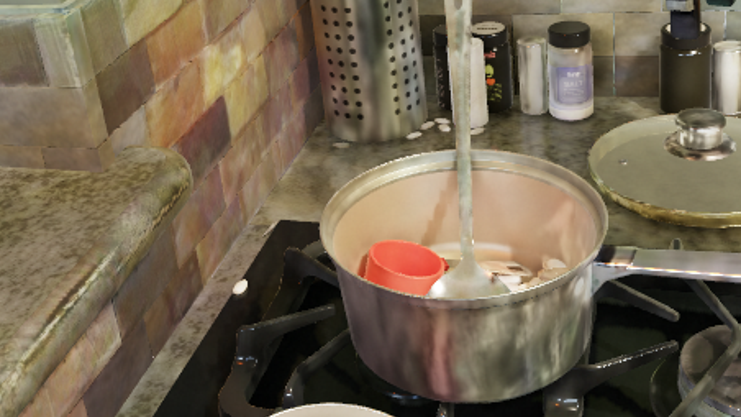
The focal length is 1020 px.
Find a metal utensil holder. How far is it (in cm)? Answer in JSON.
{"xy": [371, 40], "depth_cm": 104.6}
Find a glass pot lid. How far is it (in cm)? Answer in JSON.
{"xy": [646, 161], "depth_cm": 91.4}
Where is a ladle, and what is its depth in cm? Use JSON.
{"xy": [469, 284], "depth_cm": 68.3}
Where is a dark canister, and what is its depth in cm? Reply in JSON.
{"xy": [684, 82], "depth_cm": 102.1}
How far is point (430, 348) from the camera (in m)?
0.60
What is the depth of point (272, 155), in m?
1.03
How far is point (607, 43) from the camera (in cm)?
108.6
